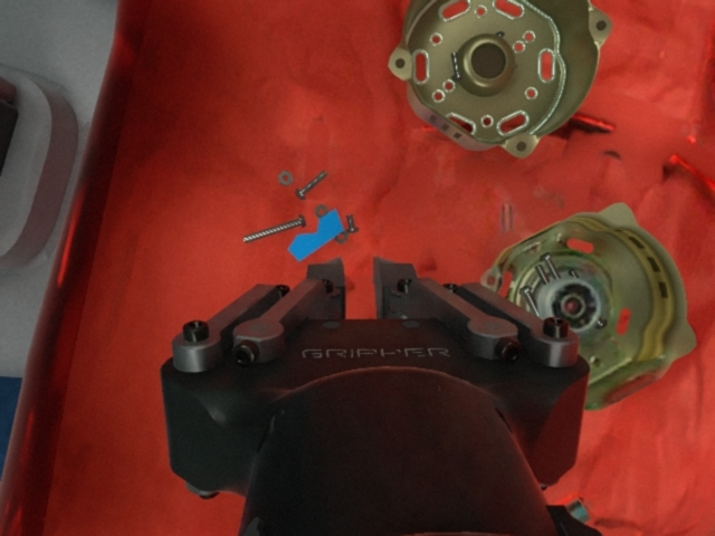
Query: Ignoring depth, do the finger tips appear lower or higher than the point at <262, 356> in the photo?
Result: Higher.
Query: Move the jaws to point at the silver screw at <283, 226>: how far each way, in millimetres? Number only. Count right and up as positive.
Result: -32, +10
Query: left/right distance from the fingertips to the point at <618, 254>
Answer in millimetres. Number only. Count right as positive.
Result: +123
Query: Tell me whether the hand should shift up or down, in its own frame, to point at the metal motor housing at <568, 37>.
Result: up
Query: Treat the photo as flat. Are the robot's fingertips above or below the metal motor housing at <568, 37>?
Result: Below.
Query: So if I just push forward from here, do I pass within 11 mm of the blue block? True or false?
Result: False.
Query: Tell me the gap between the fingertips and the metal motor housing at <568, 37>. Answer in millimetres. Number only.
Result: 137
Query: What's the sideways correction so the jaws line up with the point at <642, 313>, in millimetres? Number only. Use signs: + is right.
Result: +134
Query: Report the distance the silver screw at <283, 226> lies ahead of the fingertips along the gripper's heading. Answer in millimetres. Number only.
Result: 22
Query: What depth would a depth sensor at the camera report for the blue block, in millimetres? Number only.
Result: 250
